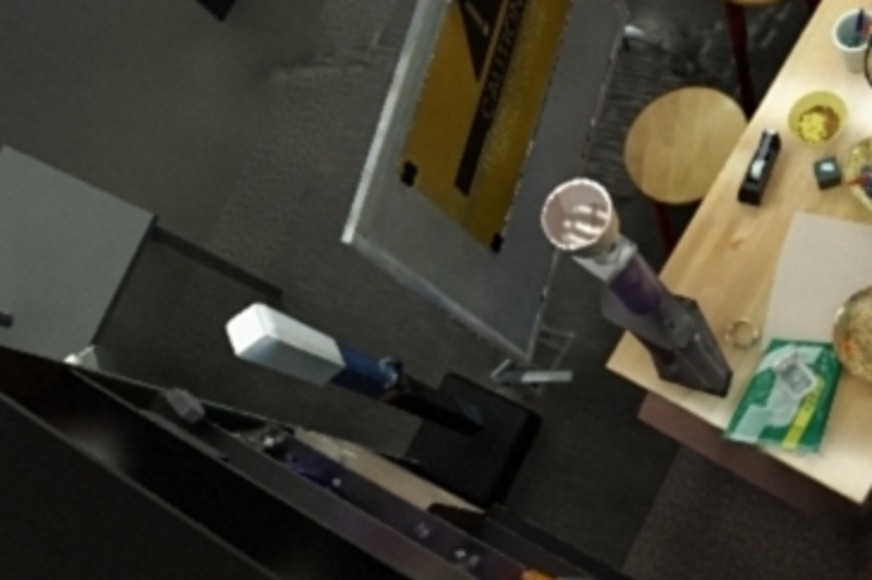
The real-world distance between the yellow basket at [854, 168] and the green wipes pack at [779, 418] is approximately 0.55 meters.
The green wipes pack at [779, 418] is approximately 0.16 meters in width.
